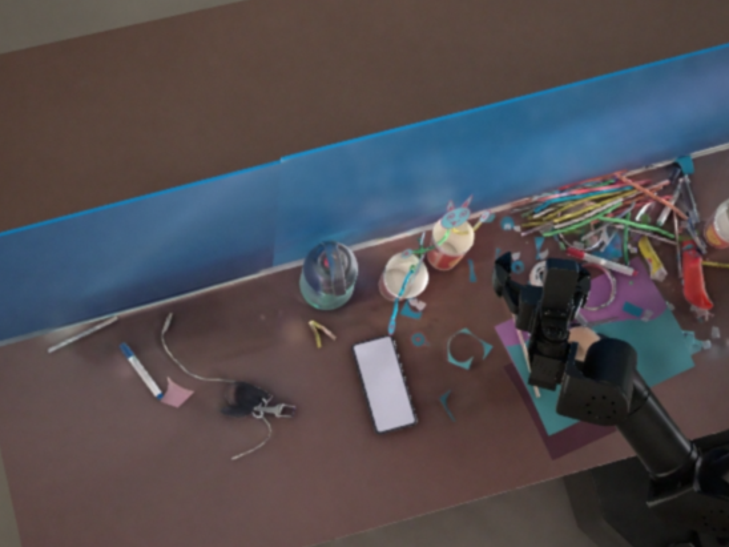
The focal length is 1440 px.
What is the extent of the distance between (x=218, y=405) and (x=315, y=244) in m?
0.317

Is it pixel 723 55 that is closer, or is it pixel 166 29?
pixel 723 55

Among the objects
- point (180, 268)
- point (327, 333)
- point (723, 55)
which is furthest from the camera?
point (327, 333)

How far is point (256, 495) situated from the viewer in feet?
7.847

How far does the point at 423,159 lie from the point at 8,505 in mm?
1443

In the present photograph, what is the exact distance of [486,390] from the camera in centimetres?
246.7

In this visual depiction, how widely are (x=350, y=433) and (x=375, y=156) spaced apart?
0.592 metres

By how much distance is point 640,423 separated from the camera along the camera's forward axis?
6.805 ft

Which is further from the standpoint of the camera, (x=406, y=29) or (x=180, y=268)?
(x=406, y=29)

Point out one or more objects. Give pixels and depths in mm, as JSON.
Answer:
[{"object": "red utility knife", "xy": [693, 286], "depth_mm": 2520}, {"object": "phone", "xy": [381, 361], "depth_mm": 2454}, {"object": "teal paper sheet", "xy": [665, 338], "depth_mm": 2514}]

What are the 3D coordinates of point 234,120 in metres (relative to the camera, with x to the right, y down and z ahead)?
(-0.230, -0.271, 2.547)

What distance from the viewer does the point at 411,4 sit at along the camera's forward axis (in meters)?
2.629

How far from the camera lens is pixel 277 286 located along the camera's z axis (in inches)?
97.66

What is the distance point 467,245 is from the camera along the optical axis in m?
2.469

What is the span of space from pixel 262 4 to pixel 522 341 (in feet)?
2.515

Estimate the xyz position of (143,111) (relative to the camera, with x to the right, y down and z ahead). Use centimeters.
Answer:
(-39.1, -28.6, 253.7)

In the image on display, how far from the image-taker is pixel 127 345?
2.435 metres

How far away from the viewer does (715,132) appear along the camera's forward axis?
2496 millimetres
